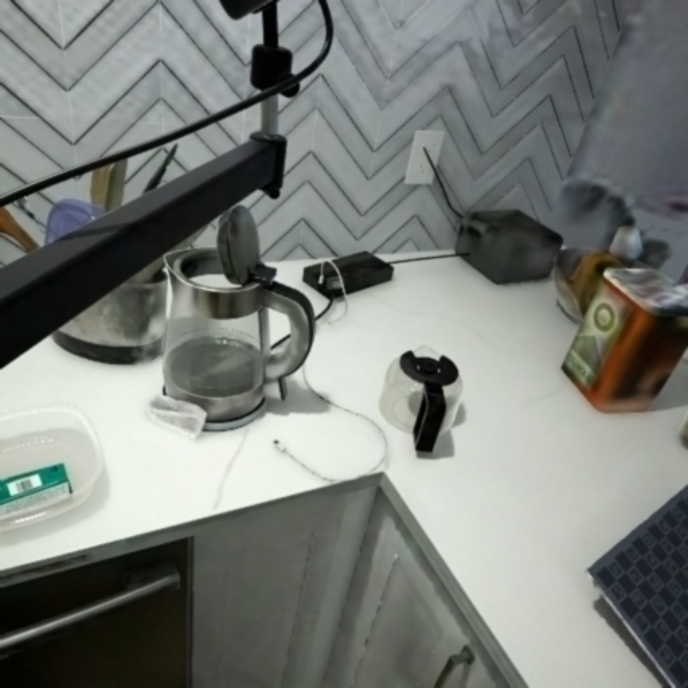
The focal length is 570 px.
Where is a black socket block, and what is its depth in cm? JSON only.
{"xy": [355, 276], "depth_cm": 122.3}
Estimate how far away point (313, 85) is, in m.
1.106
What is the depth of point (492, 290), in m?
1.351
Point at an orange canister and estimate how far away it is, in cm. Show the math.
Location: (617, 351)
Edge pixels: (599, 411), (662, 274)
Span in the image = sqrt((662 - 599)**2 + (411 - 274)**2) = 151 px
True span ~ 26.7 cm
Depth = focal length * true span / span in the image = 570 * 26.7 / 151 = 100.8 cm
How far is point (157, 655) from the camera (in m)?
0.883
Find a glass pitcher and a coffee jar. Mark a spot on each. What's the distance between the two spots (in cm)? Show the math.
Glass pitcher: at (234, 341), depth ~ 76.6 cm
Coffee jar: at (434, 386), depth ~ 84.0 cm
Offset across the image ~ 28.7 cm
Depth offset = 84.0 - 76.6 = 7.4 cm
Total distance = sqrt(offset across the image**2 + depth offset**2) = sqrt(28.7**2 + 7.4**2) = 29.6 cm
